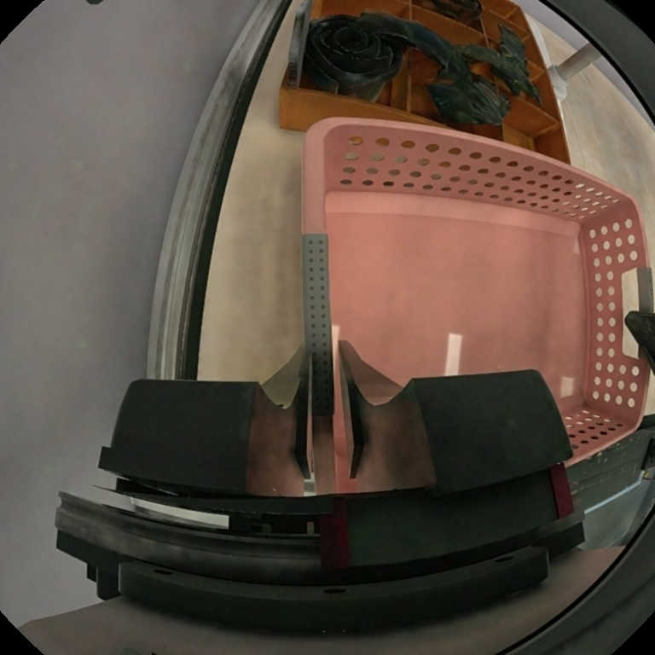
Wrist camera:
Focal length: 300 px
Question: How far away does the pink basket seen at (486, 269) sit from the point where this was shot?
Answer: 8.5 inches

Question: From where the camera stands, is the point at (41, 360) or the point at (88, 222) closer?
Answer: the point at (41, 360)

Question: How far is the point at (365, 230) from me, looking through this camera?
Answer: 8.2 inches

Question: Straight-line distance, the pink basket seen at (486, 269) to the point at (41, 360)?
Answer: 12.0 inches

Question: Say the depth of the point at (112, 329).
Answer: 6.9 inches

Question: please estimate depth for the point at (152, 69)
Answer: 4.9 inches

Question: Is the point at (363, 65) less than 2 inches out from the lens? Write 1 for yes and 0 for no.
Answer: 0

